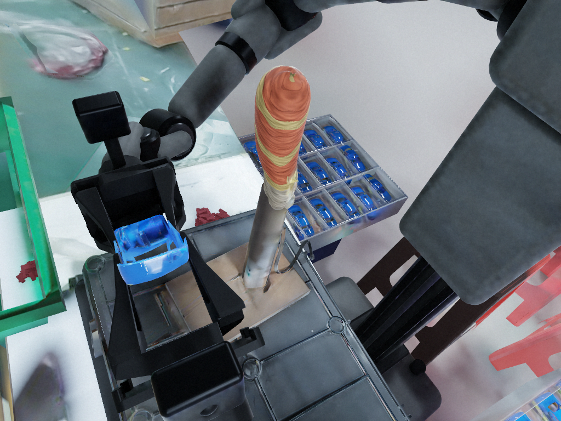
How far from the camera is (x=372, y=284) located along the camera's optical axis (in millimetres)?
1380

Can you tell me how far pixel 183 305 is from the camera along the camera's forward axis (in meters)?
0.445

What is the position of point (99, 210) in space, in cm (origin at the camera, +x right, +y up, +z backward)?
(-16.6, 0.0, -35.6)

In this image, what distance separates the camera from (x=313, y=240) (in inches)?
44.81

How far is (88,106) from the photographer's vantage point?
0.351m

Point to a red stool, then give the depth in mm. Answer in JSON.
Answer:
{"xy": [530, 347], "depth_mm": 1272}

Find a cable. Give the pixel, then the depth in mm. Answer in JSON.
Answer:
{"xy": [277, 259], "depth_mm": 436}

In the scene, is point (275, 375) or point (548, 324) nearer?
point (275, 375)

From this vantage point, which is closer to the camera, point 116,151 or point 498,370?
point 116,151

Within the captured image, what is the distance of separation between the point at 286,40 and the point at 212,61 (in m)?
0.126

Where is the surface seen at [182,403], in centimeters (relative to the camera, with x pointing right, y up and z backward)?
(-4.5, -8.9, -18.0)

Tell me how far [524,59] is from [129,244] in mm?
413

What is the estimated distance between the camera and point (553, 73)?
35.2 cm

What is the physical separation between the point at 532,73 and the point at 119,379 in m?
0.429

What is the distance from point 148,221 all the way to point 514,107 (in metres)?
0.400

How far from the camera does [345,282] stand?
128.8 cm

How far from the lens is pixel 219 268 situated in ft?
1.587

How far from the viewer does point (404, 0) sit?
16.00 inches

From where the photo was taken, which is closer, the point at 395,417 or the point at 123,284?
the point at 123,284
